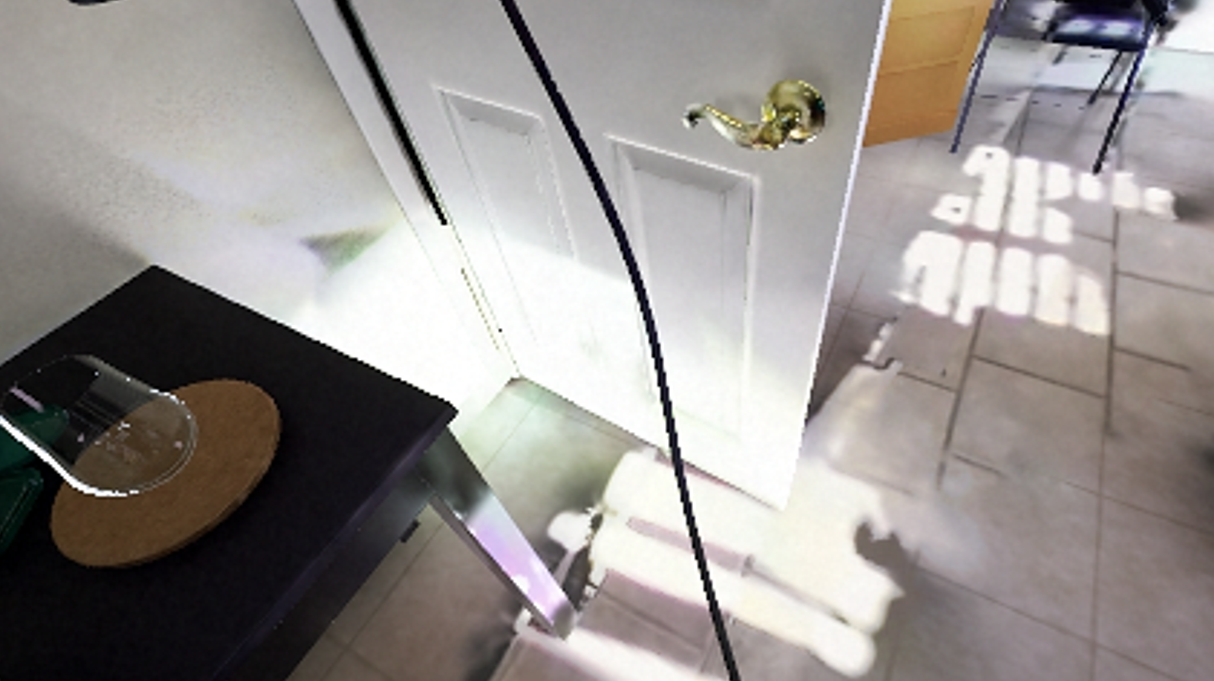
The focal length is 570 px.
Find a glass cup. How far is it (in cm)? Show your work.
Location: (99, 457)
Edges: (69, 481), (123, 372)
Apparent size = sqrt((123 - 69)^2 + (481 - 372)^2) = 122 px
Real size ≈ 9.1 cm
Depth = focal length * real size / apparent size = 570 * 9.1 / 122 = 42.5 cm
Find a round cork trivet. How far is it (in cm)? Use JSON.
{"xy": [122, 532], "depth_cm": 47.2}
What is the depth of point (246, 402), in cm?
55.2
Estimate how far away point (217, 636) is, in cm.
42.4
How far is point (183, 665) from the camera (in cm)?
41.3
